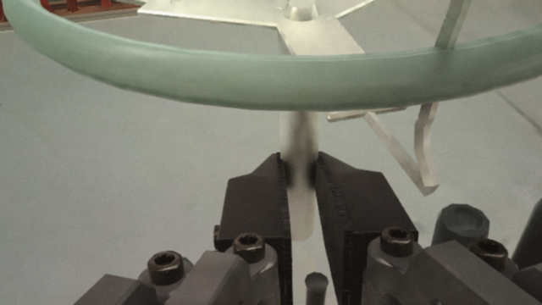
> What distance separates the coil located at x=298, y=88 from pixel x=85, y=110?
516 millimeters
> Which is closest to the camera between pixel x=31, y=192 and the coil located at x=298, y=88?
the coil located at x=298, y=88
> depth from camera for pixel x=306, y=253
342 millimeters
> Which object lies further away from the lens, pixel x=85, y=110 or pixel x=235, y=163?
pixel x=85, y=110
